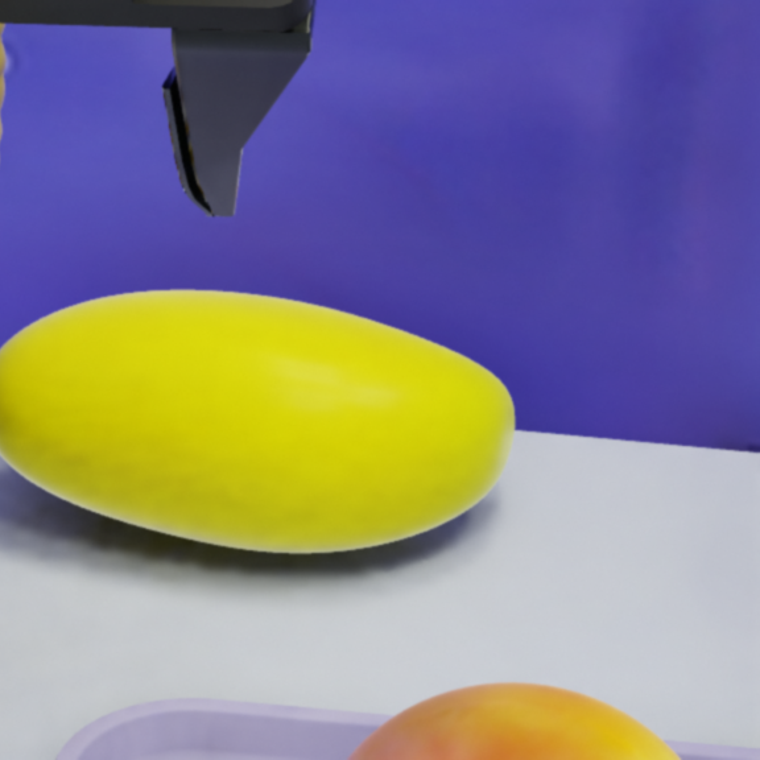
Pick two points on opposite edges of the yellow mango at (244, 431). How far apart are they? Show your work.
Physical size ≈ 5.5 cm
Edges: (223, 546), (269, 297)
Size in pixels = √((269 − 223)² + (546 − 297)²) = 253 px
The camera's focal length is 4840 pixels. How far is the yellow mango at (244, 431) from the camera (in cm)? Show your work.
Distance from the camera = focal length × physical size ÷ size in pixels = 4840 × 5.5 ÷ 253 = 105.2 cm
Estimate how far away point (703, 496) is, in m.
1.08
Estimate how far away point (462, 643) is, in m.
1.03
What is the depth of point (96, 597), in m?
1.05
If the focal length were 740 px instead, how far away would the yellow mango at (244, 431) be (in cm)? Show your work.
Distance from the camera = focal length × physical size ÷ size in pixels = 740 × 5.5 ÷ 253 = 16.1 cm
